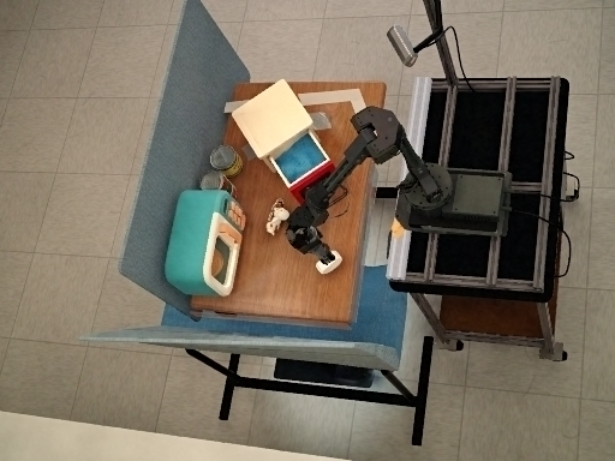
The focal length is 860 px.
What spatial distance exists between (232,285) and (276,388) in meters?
0.690

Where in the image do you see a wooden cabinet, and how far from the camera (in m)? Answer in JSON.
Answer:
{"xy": [260, 129], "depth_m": 1.960}

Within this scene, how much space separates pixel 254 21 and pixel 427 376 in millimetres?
1431

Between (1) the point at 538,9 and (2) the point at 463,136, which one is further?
(1) the point at 538,9

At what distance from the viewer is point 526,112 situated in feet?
6.312

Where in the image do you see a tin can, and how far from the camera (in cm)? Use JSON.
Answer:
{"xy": [226, 154], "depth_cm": 202.2}

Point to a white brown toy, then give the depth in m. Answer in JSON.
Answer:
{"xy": [282, 214], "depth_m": 1.947}

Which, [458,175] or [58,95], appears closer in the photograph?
[458,175]

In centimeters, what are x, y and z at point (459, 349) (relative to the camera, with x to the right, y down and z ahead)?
(42.4, 33.3, 239.1)

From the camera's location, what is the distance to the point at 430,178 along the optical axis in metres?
1.722

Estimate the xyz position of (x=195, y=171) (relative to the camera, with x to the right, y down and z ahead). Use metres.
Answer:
(-0.263, -0.139, 2.008)

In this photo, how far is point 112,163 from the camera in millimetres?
3017

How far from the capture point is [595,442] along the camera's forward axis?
2222 mm

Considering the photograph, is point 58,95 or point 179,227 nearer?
point 179,227

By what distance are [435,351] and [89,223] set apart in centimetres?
128.3

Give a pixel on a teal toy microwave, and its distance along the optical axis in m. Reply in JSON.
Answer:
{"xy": [203, 249], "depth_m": 1.832}

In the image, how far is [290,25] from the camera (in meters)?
3.002

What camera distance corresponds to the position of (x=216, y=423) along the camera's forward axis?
2552 mm

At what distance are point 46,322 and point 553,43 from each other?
1.873 m

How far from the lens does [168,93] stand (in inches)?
73.72

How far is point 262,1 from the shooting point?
3.077 metres
